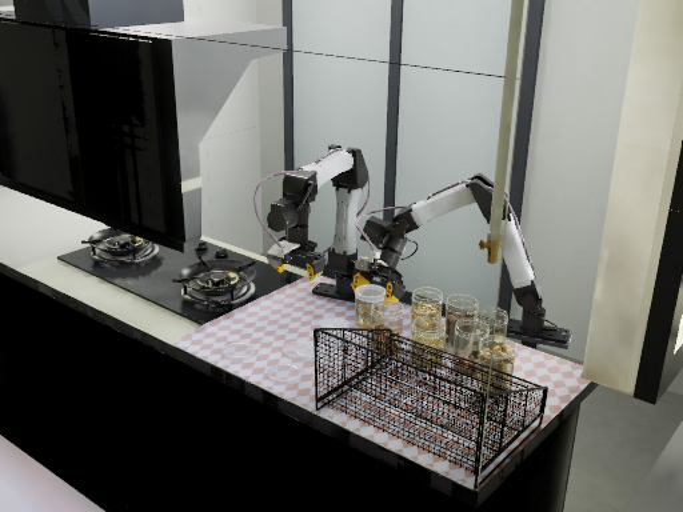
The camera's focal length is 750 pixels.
shallower of point x=611, y=79 and the black wire rack @ x=480, y=423: The black wire rack @ x=480, y=423.
depth of point x=562, y=64: 3.16 m.
closer to camera (point x=351, y=190 vs point x=436, y=259): Point x=351, y=190.
farther from camera (point x=112, y=148 vs point x=119, y=302): Point x=119, y=302.
point x=178, y=174 depth value: 1.79 m.
dist point x=436, y=259 to point x=562, y=64: 1.16 m.
